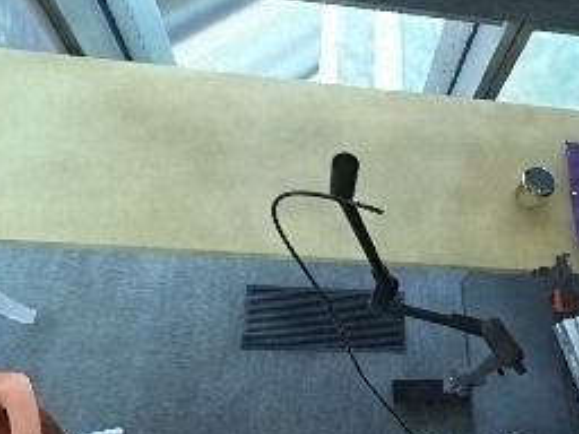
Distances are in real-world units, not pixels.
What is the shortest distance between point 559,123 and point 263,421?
49.07 inches

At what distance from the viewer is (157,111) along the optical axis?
42.52 inches

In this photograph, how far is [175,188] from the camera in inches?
38.77

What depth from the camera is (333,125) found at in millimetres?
1055

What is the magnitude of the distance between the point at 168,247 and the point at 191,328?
746 mm

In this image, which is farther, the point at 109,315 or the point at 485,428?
the point at 109,315

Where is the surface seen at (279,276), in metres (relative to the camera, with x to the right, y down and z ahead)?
(-0.021, 0.232, 1.661)

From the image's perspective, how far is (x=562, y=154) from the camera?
1.00 m

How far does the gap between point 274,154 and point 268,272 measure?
738 millimetres

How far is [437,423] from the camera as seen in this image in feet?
4.52

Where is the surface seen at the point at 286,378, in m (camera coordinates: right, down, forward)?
(-0.001, 0.557, 1.483)

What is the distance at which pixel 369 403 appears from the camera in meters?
1.43

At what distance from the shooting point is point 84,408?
4.853ft

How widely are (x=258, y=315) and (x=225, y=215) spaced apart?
73.3cm

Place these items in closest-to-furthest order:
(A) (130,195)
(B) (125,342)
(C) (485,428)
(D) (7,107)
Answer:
(C) (485,428) < (A) (130,195) < (D) (7,107) < (B) (125,342)

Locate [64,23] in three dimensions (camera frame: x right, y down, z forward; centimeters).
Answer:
(-47.1, -41.1, 114.3)

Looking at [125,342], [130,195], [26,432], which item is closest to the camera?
[26,432]

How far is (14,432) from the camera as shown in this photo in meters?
0.76

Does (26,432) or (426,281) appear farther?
(426,281)

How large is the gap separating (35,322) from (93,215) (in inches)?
34.51

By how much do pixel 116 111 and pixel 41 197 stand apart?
24.0 cm

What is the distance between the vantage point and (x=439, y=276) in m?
1.63

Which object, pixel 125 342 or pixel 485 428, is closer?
pixel 485 428
